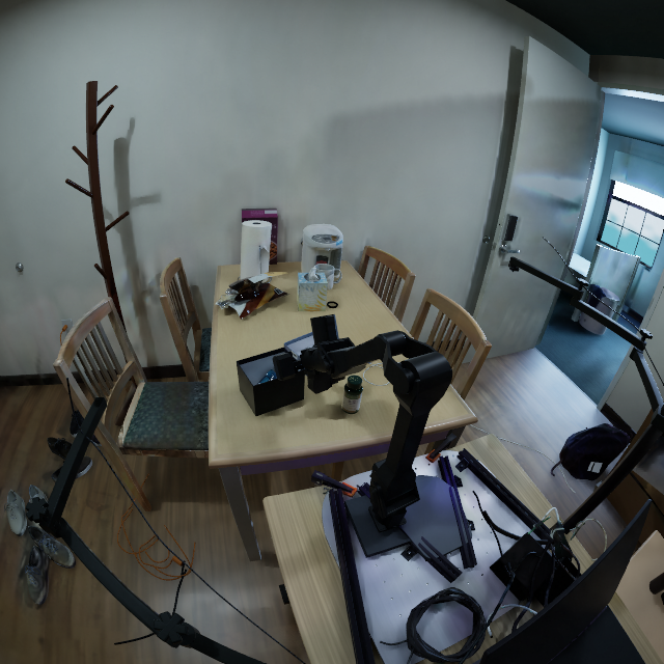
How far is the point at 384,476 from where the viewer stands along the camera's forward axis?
57.0 centimetres

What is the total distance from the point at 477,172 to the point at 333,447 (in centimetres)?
195.3

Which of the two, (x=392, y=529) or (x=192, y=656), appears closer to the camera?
(x=392, y=529)

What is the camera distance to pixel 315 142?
62.51 inches

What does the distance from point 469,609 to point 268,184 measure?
1.87 m

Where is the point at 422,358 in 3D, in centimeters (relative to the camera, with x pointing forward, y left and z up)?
(46.5, -12.8, -3.7)

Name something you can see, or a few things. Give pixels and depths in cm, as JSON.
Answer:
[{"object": "chair", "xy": [384, 258], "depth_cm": 184.3}, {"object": "rucksack", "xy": [602, 448], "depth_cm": 140.4}]

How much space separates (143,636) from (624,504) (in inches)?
93.36

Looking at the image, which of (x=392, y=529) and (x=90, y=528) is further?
(x=90, y=528)

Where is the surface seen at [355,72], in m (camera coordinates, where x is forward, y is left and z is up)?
(1.414, -0.123, 1.367)

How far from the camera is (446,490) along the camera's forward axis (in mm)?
710

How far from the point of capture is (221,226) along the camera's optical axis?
1699 mm

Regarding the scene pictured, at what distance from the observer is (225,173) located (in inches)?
61.21

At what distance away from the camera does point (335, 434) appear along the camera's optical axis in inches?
33.35

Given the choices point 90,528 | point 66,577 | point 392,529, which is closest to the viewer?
point 392,529

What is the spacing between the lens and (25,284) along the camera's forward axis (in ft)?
4.80

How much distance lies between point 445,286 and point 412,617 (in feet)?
7.05

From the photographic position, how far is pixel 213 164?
1510mm
